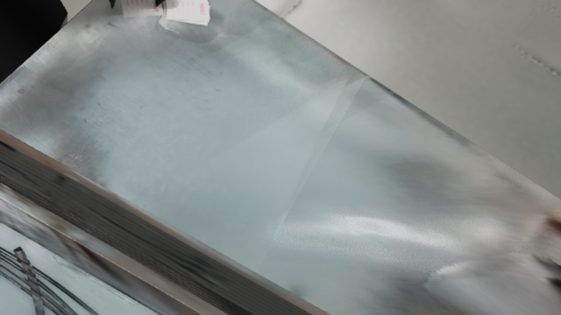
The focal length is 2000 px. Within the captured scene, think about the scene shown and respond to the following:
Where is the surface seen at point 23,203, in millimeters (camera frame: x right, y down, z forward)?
(-520, 93, 4041)

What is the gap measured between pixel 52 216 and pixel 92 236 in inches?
3.66

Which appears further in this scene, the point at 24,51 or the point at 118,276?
the point at 24,51

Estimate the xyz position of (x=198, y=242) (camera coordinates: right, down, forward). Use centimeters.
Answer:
(-16.6, 17.3, 404.2)

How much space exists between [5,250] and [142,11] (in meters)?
0.71

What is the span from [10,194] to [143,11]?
2.078 feet

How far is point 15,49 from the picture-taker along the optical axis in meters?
5.08

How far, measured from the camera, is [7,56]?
5.06 meters

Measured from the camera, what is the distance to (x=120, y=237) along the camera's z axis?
3991 mm

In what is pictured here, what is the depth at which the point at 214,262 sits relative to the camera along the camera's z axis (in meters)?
3.99

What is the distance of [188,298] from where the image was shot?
3964 millimetres

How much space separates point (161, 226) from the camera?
159.56 inches

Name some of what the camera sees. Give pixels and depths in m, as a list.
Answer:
- metal guide bar (80,247): 4.010 m
- thin dark grey strip (93,312): 4.005 m

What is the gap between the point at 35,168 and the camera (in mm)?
4060

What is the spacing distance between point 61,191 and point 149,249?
0.725 ft

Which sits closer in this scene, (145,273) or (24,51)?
(145,273)

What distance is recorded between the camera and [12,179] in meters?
4.04
